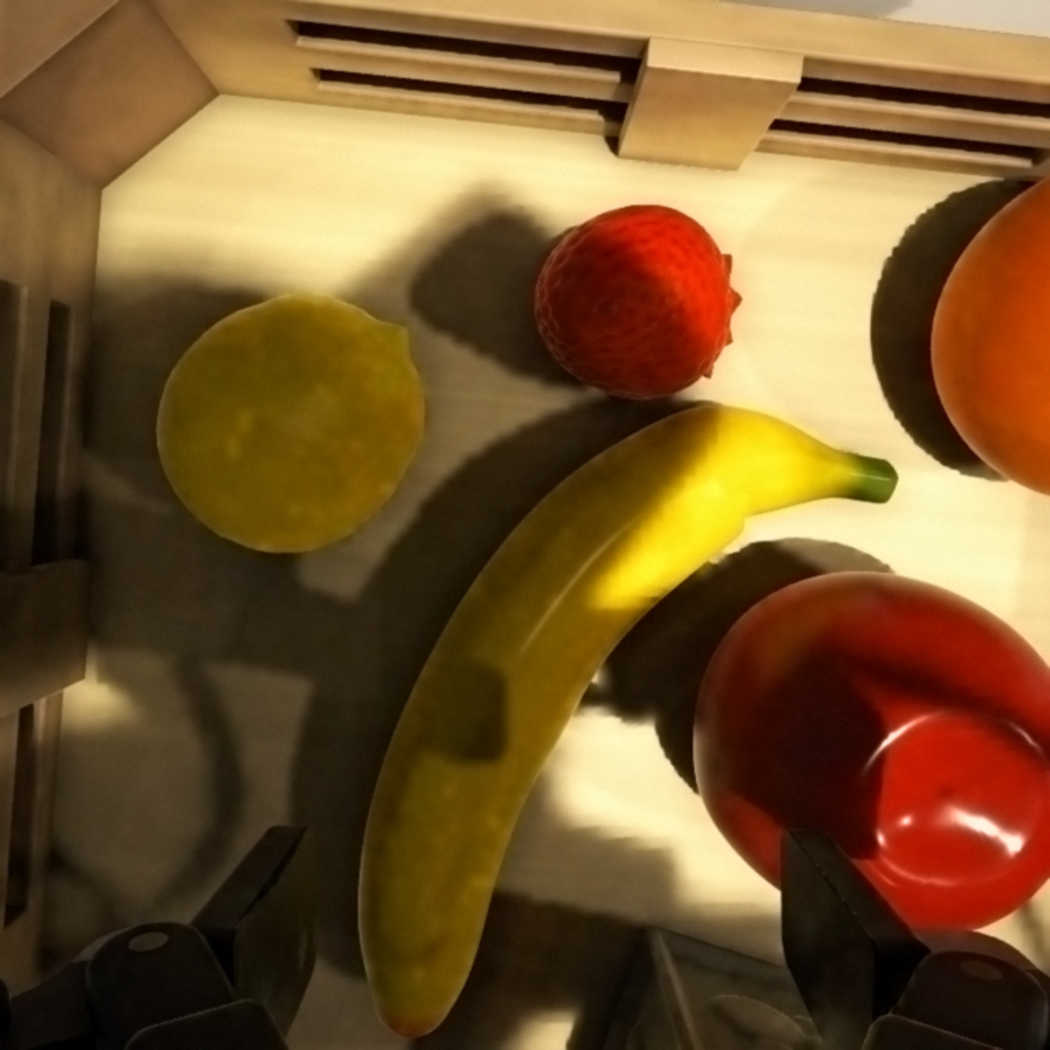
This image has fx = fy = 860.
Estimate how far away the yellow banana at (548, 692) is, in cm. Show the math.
Physical size ≈ 14.9 cm
Opposite edges: (358, 915), (782, 419)
Apparent size = √((782 − 358)² + (915 − 419)²) = 653 px
Distance = focal length × physical size / apparent size = 860 × 14.9 / 653 = 19.6 cm
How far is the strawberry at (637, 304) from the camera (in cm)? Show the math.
Physical size ≈ 4.2 cm
Opposite edges: (588, 385), (691, 217)
Apparent size = √((691 − 588)² + (385 − 217)²) = 197 px
Distance = focal length × physical size / apparent size = 860 × 4.2 / 197 = 18.3 cm
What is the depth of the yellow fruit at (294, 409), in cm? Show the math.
Physical size ≈ 5.5 cm
Opposite edges: (239, 543), (339, 301)
Apparent size = √((339 − 239)² + (543 − 301)²) = 262 px
Distance = focal length × physical size / apparent size = 860 × 5.5 / 262 = 18.1 cm
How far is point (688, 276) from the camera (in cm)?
18.1
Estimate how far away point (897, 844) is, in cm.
15.6
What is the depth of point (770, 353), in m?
0.221
